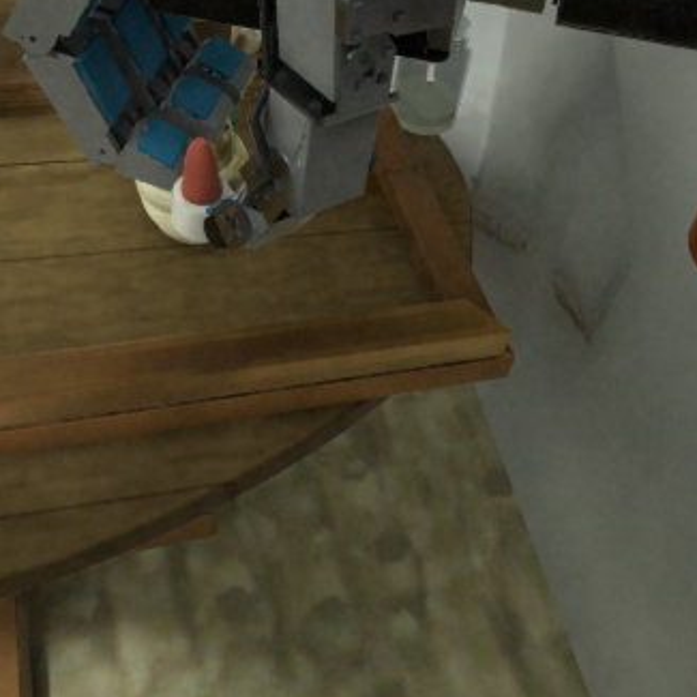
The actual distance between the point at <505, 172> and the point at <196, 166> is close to 1032 millimeters.
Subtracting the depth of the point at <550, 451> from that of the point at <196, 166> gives -946 millimeters.
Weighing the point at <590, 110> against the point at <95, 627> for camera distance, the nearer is the point at <590, 110>.
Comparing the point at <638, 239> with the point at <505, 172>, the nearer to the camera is the point at <638, 239>.
